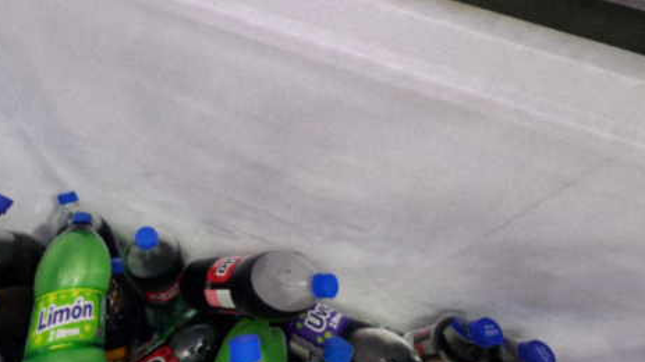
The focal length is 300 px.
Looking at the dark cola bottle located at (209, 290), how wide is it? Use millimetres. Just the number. 81
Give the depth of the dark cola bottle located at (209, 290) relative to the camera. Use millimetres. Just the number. 470
